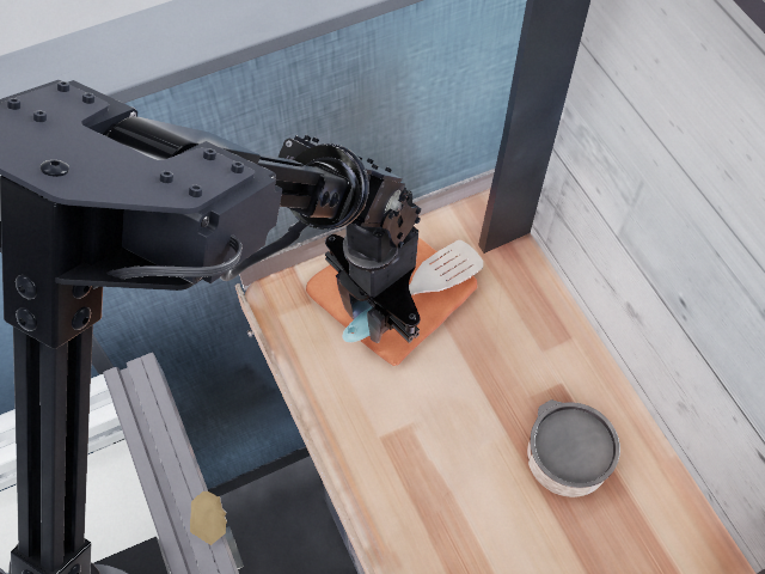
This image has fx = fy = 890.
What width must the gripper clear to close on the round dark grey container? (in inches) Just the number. 2.6
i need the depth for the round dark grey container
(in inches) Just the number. 26.2
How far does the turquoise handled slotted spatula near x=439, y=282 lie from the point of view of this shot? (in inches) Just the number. 29.1
